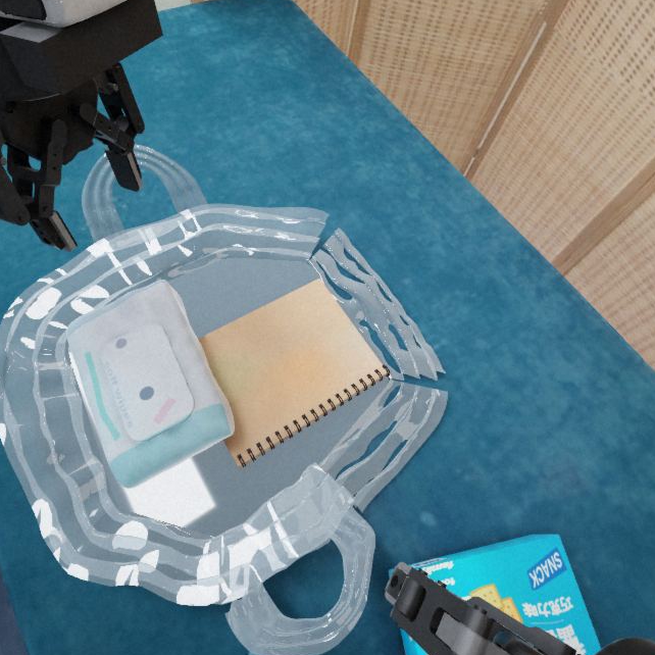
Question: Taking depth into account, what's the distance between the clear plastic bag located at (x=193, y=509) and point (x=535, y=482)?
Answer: roughly 36 centimetres

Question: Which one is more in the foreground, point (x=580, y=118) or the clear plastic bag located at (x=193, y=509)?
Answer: the clear plastic bag located at (x=193, y=509)

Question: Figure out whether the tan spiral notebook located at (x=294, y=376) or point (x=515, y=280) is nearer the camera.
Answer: the tan spiral notebook located at (x=294, y=376)

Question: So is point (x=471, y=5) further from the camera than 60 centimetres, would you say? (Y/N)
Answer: Y

